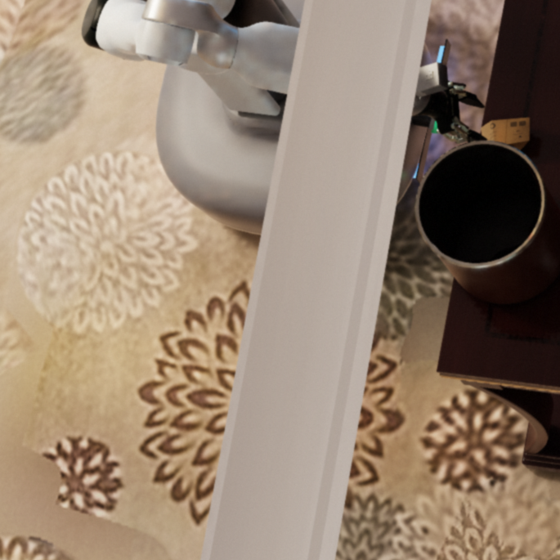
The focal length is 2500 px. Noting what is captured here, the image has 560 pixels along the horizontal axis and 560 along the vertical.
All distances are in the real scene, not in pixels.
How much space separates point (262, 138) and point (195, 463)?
717 millimetres

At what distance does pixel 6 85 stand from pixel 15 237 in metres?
0.372

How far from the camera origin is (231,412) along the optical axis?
8.181 feet

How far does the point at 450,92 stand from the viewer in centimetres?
431.2

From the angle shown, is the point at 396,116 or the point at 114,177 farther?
the point at 114,177

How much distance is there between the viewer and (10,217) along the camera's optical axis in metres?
5.660

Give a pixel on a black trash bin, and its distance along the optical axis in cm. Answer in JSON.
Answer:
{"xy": [486, 233], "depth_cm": 443.8}

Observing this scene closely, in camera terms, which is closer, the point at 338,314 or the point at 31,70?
the point at 338,314

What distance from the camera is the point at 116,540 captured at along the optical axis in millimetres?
5368

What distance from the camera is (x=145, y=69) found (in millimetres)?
5668

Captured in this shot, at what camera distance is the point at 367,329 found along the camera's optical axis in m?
2.612

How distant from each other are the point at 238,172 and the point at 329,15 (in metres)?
2.620

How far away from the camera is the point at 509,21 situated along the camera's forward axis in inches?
179.35

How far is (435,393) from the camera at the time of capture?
525.7 cm

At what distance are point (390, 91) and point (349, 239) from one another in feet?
0.579

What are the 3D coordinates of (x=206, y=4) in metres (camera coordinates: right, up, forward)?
(-0.120, 0.450, 4.078)

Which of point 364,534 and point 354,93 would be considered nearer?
point 354,93

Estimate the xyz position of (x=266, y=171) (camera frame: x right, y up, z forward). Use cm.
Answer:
(-2.7, 22.6, 520.4)
